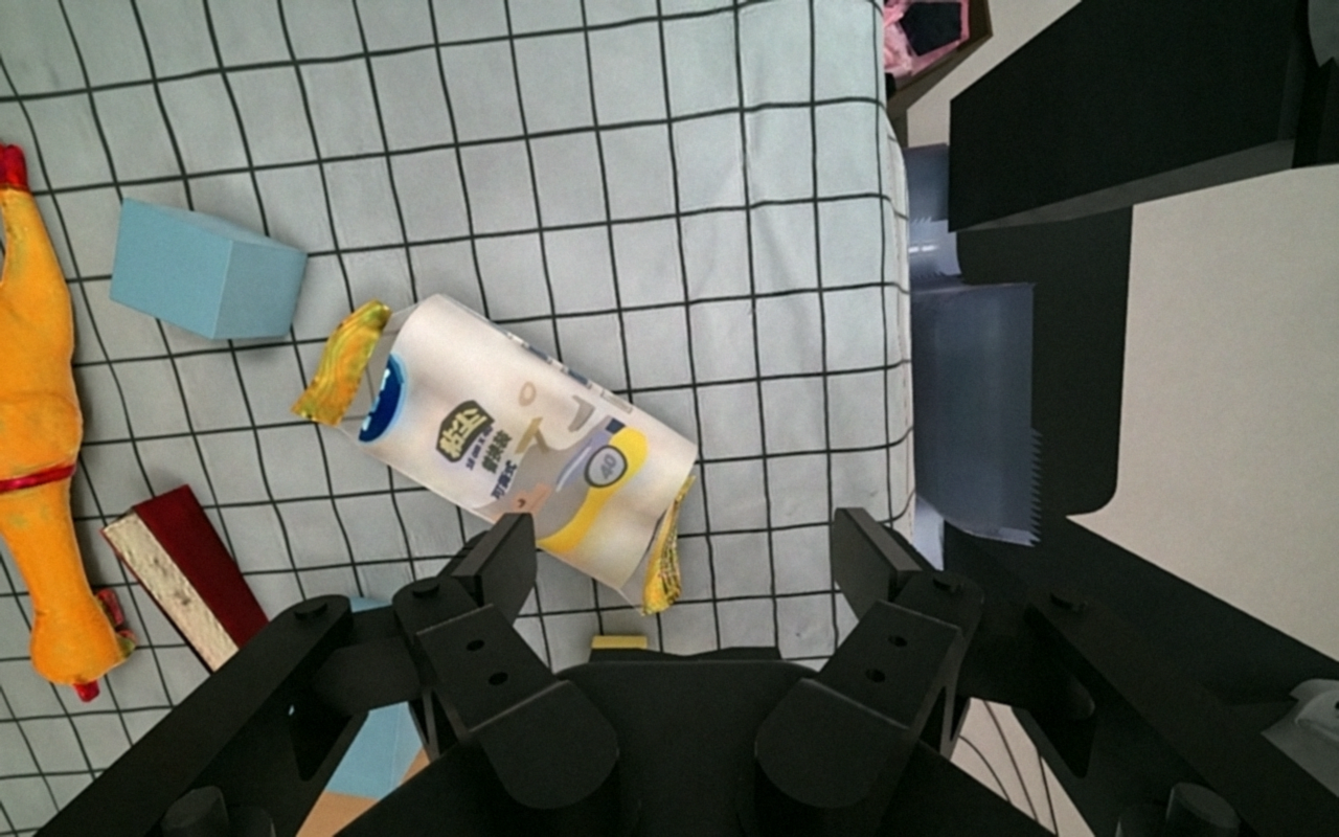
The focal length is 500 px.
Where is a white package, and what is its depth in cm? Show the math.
Pixel: (596, 473)
Endpoints: (332, 332), (675, 531)
Size in the image = √((675 - 332)² + (531 - 332)²) = 397 px
Real size ≈ 20.7 cm
Distance from the camera = focal length × real size / size in the image = 500 × 20.7 / 397 = 26.1 cm
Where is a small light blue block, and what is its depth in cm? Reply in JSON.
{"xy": [195, 266], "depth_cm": 23.1}
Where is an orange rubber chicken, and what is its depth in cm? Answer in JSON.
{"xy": [27, 506], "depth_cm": 27.7}
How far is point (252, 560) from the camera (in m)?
0.319
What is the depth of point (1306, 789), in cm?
5.4
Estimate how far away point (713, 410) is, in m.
0.293
